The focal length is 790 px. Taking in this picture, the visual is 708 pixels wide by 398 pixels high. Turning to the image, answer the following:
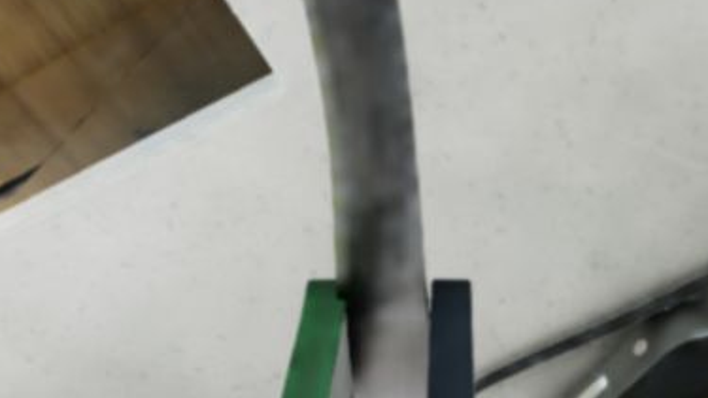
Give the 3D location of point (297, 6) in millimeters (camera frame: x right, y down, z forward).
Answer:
(-22, -77, 323)

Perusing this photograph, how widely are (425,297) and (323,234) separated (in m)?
0.25

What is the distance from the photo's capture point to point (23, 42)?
1371mm

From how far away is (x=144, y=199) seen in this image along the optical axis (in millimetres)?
381

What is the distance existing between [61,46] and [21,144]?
2.260ft

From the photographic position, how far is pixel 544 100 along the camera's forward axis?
1.079 feet

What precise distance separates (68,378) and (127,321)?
0.186 feet

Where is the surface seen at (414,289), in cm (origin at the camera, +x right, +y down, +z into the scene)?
(1.0, 1.5, 12.8)

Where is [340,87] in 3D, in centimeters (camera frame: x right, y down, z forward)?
(-0.2, -1.5, 10.9)

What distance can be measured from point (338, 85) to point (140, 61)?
697 mm

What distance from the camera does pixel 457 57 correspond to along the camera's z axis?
32.4 cm

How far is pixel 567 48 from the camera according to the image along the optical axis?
31.6 centimetres

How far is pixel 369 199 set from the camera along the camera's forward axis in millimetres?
121

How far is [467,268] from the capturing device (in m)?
0.38

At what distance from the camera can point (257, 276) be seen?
0.40 meters

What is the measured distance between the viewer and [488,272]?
37.8 cm

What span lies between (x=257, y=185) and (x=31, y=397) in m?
0.20
